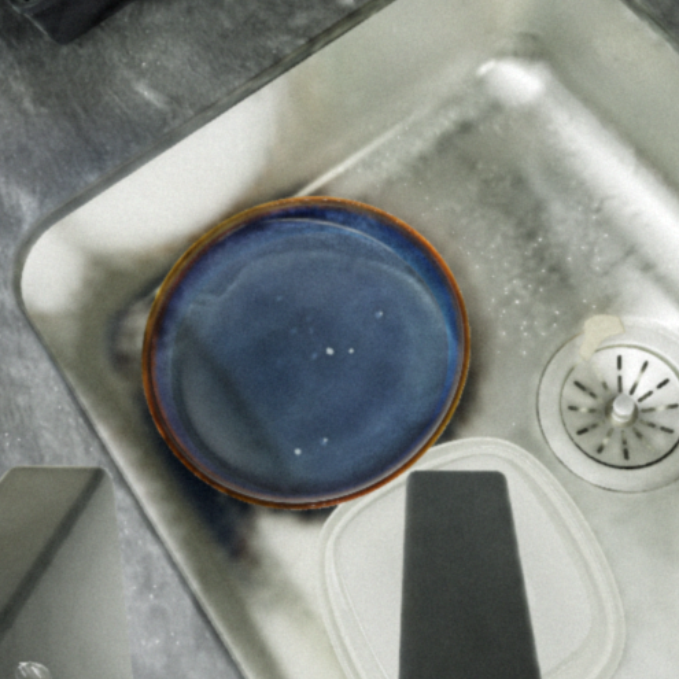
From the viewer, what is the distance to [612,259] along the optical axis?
2.197 feet

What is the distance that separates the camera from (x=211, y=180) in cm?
64.9

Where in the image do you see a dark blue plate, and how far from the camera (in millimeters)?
[343, 323], 666 millimeters

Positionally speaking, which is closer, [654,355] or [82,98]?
[82,98]

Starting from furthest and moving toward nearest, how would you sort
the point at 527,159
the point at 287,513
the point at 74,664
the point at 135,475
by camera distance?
the point at 527,159
the point at 287,513
the point at 135,475
the point at 74,664

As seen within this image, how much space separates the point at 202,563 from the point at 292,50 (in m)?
0.313

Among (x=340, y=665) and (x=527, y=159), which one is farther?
(x=527, y=159)

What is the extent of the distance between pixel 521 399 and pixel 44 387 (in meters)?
0.301

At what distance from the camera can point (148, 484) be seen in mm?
604

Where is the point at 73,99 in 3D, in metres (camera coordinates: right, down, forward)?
(-0.162, -0.147, 0.610)

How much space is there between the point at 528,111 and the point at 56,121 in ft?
1.088

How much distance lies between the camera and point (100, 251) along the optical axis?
641mm

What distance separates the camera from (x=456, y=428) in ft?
2.138

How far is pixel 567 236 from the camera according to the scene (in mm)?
682

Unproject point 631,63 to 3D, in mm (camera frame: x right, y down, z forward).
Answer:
(187, -176, 613)

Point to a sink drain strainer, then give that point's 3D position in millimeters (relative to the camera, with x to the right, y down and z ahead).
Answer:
[604,408], at (180, 47, 660)

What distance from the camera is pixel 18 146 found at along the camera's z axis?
1.983ft

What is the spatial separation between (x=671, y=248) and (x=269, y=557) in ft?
1.112

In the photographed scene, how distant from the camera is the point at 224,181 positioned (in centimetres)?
65.8
